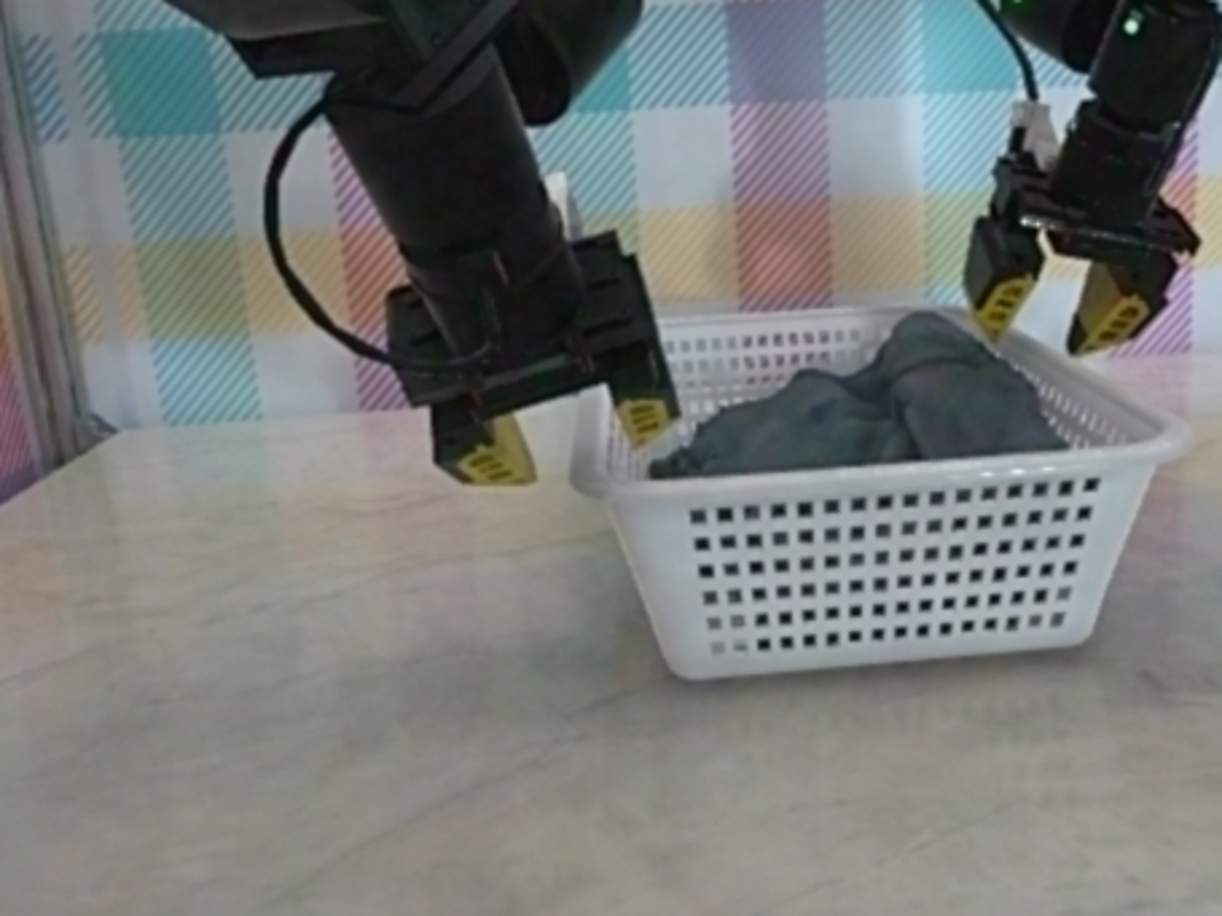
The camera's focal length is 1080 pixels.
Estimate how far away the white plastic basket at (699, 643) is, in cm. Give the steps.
True span ≈ 22.4 cm
Opposite edges: (607, 503), (1154, 467)
Span in pixels = √((1154 − 607)² + (503 − 467)²) = 548 px
Distance from the camera = focal length × true span / span in pixels = 1080 × 22.4 / 548 = 44.1 cm
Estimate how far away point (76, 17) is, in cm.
89.3
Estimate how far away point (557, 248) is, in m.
0.380
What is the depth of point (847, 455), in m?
0.654
